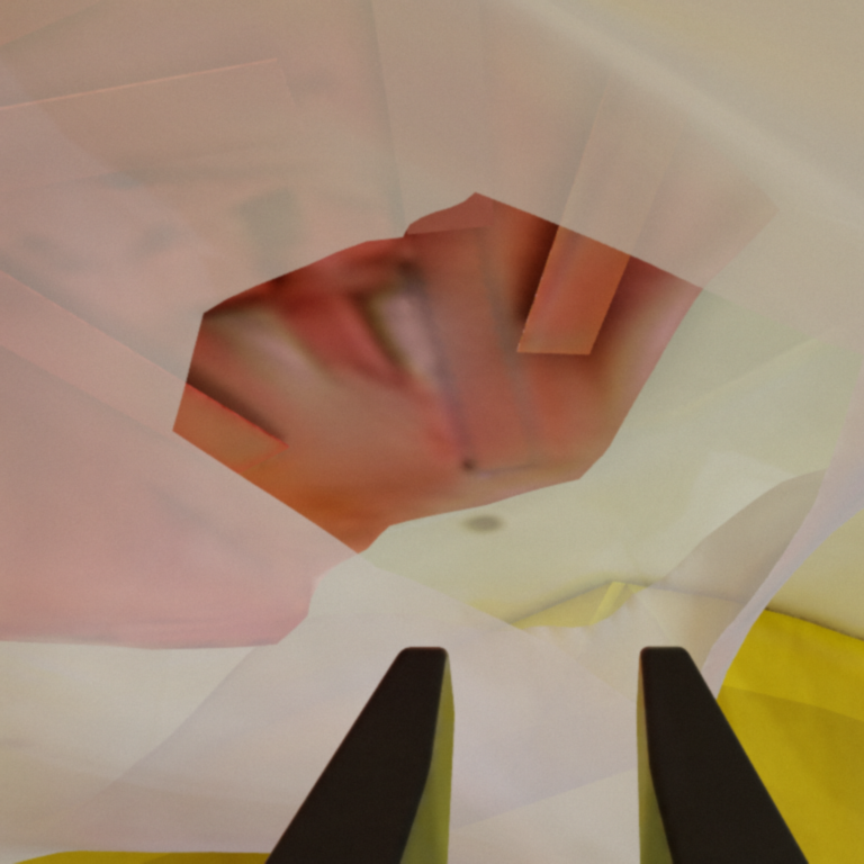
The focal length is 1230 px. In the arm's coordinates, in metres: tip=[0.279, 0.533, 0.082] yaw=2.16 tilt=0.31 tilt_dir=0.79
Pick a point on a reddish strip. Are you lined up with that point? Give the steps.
Reddish strip: pixel (582, 298)
Going straight down, the gripper lands at: (518, 198)
Offset right in the picture: about 0.007 m
Offset up in the picture: about -0.013 m
Picture right, in the arm's axes = (cos(yaw), sin(yaw)) = (cos(2.16), sin(2.16)) = (-0.556, 0.831)
Picture up, in the arm's axes = (-sin(yaw), cos(yaw)) = (-0.831, -0.556)
Move = offset right * picture right + offset up * picture up = 0.007 * (-0.556, 0.831) + (-0.013) * (-0.831, -0.556) = (0.007, 0.013) m
New position = tip + move = (0.279, 0.533) + (0.007, 0.013) = (0.286, 0.546) m
Distance to move = sqrt(0.007^2 + 0.013^2) = 0.015 m
Lined up (within 0.02 m)? 0.015 < 0.02, so yes
